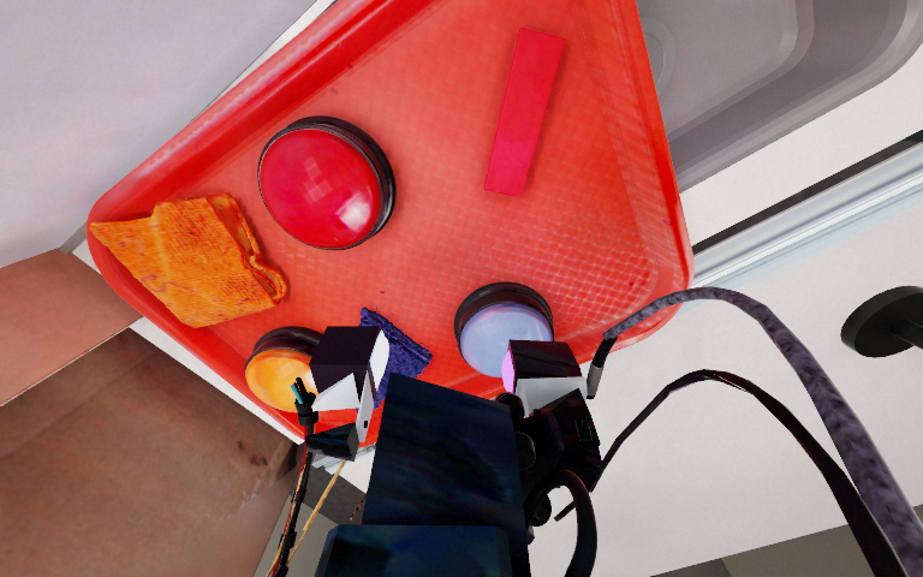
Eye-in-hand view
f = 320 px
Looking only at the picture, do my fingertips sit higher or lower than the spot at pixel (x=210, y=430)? Higher
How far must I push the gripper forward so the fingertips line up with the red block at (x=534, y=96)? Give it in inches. About 3.1 inches
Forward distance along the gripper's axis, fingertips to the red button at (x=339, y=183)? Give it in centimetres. About 5.9 centimetres
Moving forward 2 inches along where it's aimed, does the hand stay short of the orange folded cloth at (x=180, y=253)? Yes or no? Yes
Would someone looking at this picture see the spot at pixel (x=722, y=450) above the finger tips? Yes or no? No
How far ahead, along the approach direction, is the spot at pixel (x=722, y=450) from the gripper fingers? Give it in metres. About 0.118 metres
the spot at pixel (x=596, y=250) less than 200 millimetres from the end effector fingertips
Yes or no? Yes
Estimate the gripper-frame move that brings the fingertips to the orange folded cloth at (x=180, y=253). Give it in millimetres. 183 millimetres left, 19 millimetres up and 76 millimetres forward
